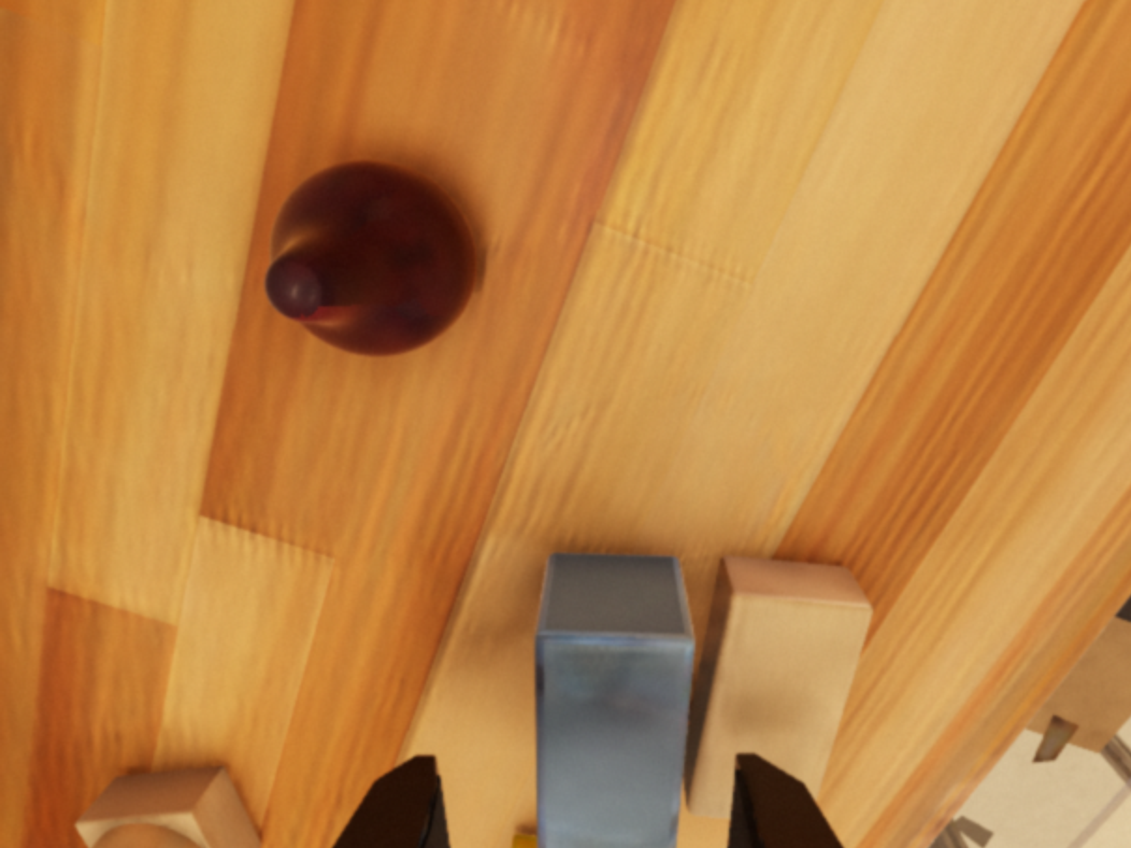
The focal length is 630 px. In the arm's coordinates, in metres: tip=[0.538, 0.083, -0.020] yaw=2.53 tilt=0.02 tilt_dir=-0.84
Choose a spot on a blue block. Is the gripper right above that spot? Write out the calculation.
Blue block: at (629, 718)
Where the gripper would land: (591, 766)
Error right in the picture ≈ 0.007 m
Error up in the picture ≈ 0.012 m
Picture right, in the arm's axes = (cos(yaw), sin(yaw)) = (cos(2.53), sin(2.53)) = (-0.819, 0.574)
Picture up, in the arm's axes = (-sin(yaw), cos(yaw)) = (-0.574, -0.819)
Move = error right × picture right + error up × picture up = 0.007 × (-0.819, 0.574) + 0.012 × (-0.574, -0.819) = (-0.013, -0.006) m
New position = tip + move = (0.538, 0.083) + (-0.013, -0.006) = (0.525, 0.077) m
Distance to move = √((-0.013)² + (-0.006)²) = 0.014 m
Lined up (within 0.02 m)? 0.014 < 0.02, so yes
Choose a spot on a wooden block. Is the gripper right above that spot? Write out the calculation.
Wooden block: at (225, 832)
Where the gripper would land: (591, 766)
Error right in the picture ≈ -0.094 m
Error up in the picture ≈ -0.047 m
Picture right, in the arm's axes = (cos(yaw), sin(yaw)) = (cos(2.53), sin(2.53)) = (-0.819, 0.574)
Picture up, in the arm's axes = (-sin(yaw), cos(yaw)) = (-0.574, -0.819)
Move = error right × picture right + error up × picture up = -0.094 × (-0.819, 0.574) + (-0.047) × (-0.574, -0.819) = (0.104, -0.015) m
New position = tip + move = (0.538, 0.083) + (0.104, -0.015) = (0.642, 0.068) m
Distance to move = √(0.104² + (-0.015)²) = 0.105 m
Lined up (within 0.02 m)? 0.105 ≥ 0.02, so no
